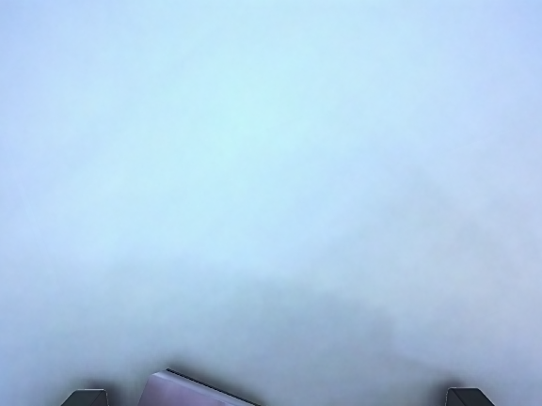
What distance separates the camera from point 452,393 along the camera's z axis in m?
0.064

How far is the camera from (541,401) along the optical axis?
2.66 inches

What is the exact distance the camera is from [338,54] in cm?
6.9

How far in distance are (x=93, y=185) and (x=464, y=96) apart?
0.330ft

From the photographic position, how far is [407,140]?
0.224 ft

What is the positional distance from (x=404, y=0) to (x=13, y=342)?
138 mm

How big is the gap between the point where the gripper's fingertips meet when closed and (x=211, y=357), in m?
0.025

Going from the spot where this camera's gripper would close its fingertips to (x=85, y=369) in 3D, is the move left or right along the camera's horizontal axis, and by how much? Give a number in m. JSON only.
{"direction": "left", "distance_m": 0.051}

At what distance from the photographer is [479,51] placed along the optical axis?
68 millimetres

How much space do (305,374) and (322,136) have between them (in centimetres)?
6.3

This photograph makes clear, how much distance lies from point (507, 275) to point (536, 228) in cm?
1.4

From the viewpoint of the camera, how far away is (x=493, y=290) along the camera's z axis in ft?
0.222

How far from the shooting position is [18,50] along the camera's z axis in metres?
0.070

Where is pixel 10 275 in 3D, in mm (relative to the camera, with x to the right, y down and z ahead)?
(-69, 19, 70)

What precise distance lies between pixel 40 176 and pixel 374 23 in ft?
0.319

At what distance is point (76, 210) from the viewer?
0.228 feet

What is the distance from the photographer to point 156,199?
6.9cm

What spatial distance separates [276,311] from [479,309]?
0.175ft

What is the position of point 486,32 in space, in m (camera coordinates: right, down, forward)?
(0.057, -0.045, 0.068)

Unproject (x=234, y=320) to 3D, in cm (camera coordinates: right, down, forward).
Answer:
(-1.0, 3.1, 6.9)

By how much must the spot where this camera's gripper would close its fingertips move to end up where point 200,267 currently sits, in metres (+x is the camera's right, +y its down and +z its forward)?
(-0.020, -0.038, -0.010)
